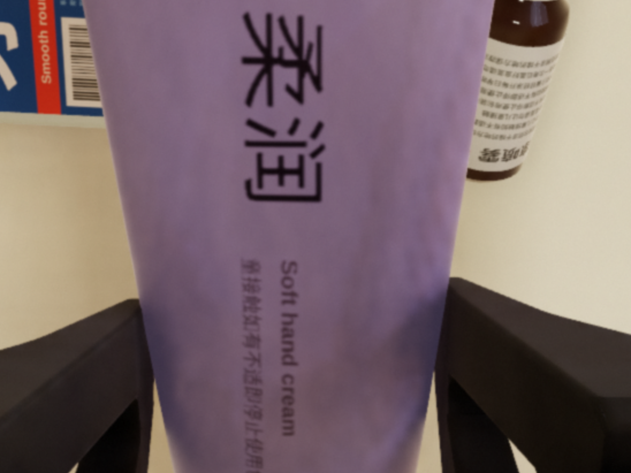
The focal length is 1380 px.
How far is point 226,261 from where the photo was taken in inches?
5.84

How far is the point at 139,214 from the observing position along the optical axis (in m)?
0.149

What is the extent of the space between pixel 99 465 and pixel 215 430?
0.045 feet

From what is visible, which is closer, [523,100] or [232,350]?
[232,350]

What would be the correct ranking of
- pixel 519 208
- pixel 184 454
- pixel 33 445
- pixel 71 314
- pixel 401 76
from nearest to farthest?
1. pixel 33 445
2. pixel 401 76
3. pixel 184 454
4. pixel 519 208
5. pixel 71 314

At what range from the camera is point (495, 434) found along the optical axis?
0.156m

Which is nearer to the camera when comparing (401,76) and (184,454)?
(401,76)

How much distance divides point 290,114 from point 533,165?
21.8 cm

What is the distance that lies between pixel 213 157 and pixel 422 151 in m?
0.022

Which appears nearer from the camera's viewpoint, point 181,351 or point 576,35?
point 181,351

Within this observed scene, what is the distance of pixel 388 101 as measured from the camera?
139 millimetres

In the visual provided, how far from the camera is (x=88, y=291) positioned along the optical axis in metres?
0.378

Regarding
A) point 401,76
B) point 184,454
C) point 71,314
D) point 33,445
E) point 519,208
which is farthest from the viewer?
point 71,314

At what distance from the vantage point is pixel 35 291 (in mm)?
378

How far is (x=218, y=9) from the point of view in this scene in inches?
5.31

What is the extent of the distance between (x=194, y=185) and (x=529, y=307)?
0.037m

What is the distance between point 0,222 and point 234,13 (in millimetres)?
240

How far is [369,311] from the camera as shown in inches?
5.91

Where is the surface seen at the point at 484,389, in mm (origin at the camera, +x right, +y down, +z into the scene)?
(16, 15, 134)

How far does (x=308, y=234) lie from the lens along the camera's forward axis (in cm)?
14.6

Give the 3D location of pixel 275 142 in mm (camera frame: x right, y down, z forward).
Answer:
(-4, -10, 141)

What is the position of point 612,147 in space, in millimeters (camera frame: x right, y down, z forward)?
(74, -22, 346)
